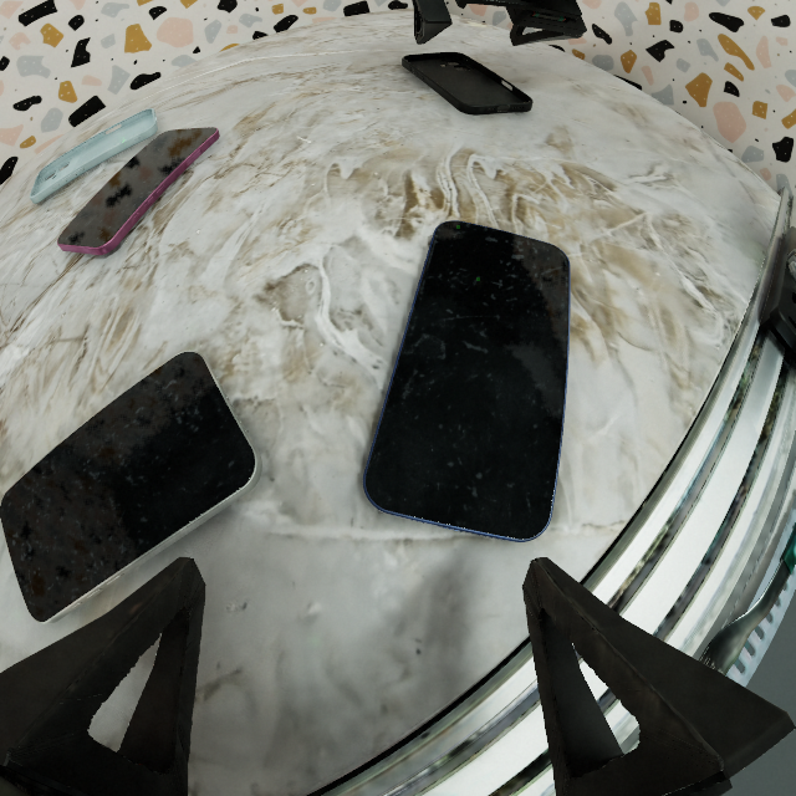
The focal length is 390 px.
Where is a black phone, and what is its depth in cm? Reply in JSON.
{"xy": [503, 437], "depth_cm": 14.3}
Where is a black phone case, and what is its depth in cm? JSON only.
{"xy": [488, 95], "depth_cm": 27.3}
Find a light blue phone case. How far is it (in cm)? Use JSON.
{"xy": [138, 127], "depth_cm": 26.8}
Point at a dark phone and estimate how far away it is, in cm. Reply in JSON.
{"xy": [163, 157], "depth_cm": 22.4}
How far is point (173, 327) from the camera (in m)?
0.170
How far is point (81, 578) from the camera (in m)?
0.113
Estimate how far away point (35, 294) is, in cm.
18.4
